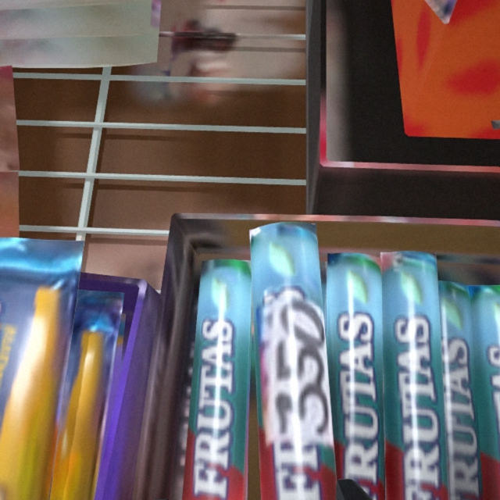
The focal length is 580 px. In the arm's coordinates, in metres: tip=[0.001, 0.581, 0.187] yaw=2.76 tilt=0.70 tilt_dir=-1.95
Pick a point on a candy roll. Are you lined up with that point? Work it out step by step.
Candy roll: pixel (290, 296)
Spot straight below the gripper: (258, 494)
Error right in the picture ≈ 0.011 m
Error up in the picture ≈ 0.052 m
Picture right, in the arm's axes = (cos(yaw), sin(yaw)) = (cos(2.76), sin(2.76)) = (-0.928, 0.372)
Picture up, in the arm's axes = (-sin(yaw), cos(yaw)) = (-0.372, -0.928)
Move = error right × picture right + error up × picture up = 0.011 × (-0.928, 0.372) + 0.052 × (-0.372, -0.928) = (-0.030, -0.044) m
Target = tip + move = (0.001, 0.581) + (-0.030, -0.044) = (-0.029, 0.537) m
Distance to move = √((-0.030)² + (-0.044)²) = 0.053 m
Lined up (within 0.02 m)? 0.053 ≥ 0.02, so no
